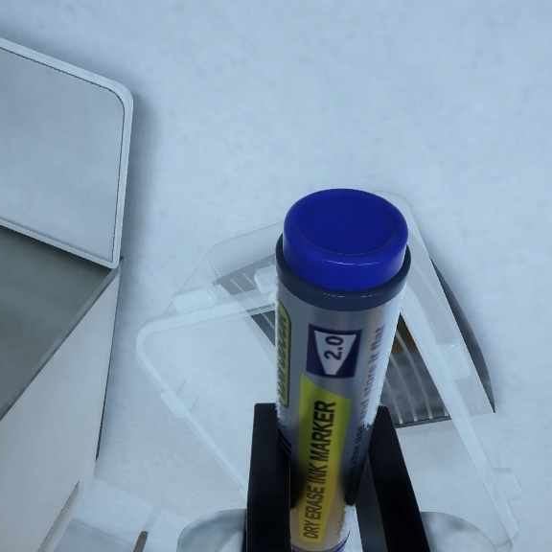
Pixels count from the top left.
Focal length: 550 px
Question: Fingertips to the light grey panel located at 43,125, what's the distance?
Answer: Approximately 189 millimetres

